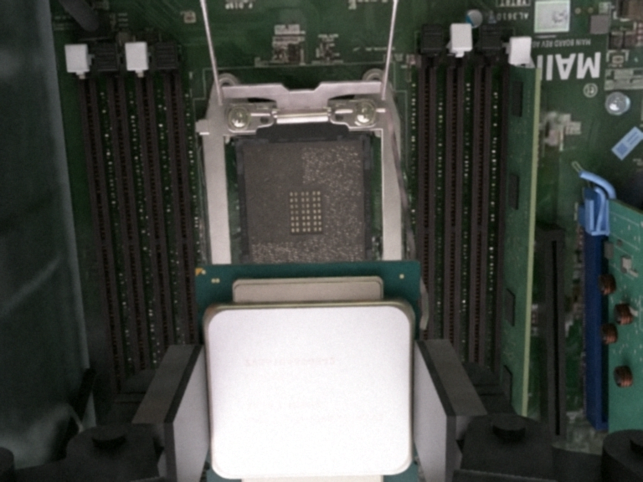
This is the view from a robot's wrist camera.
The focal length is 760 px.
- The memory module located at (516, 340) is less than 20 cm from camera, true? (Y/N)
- N
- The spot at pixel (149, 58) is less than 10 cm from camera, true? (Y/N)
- N
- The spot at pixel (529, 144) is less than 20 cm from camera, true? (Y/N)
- N
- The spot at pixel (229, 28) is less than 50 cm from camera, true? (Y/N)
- Y
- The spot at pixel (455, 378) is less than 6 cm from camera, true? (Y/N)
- N
